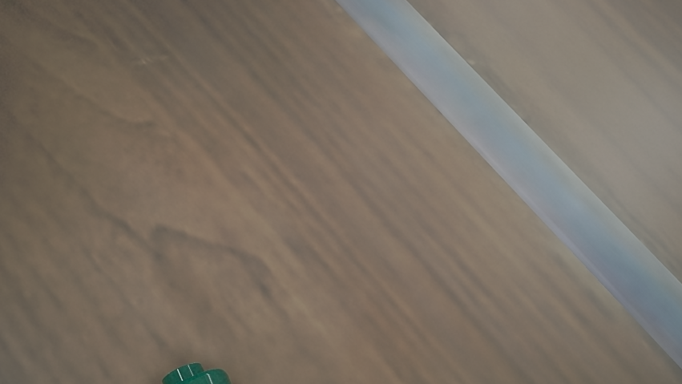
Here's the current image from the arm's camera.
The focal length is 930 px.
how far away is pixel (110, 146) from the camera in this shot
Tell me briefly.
Approximately 0.231 m.

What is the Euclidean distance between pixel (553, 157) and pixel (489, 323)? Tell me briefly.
Approximately 0.054 m.

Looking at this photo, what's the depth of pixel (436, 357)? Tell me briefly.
0.216 m, roughly.

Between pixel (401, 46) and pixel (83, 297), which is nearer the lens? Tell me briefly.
Pixel (83, 297).

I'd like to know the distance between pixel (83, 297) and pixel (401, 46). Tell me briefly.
Best guess: 0.111 m.

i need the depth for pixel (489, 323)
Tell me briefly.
0.223 m from the camera.

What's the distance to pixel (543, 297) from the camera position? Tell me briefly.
0.229 m from the camera.

